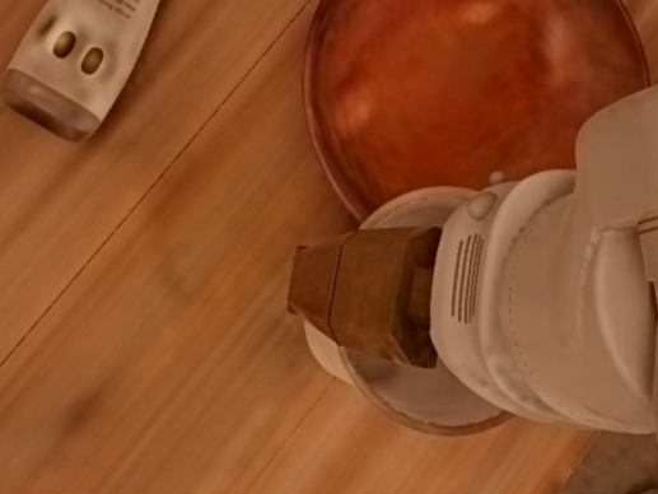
Which is farther from the spot the photo was taken from, point (560, 217) or point (172, 68)? Reply in plain English.
Answer: It's point (172, 68).
how far is it point (56, 326) to the white printed water bottle seen at (111, 35)
Reply in plain English.
Answer: Around 6.3 inches.
Give me the depth of the white printed water bottle seen at (111, 35). Reply in plain English.
Answer: About 29.9 inches from the camera.
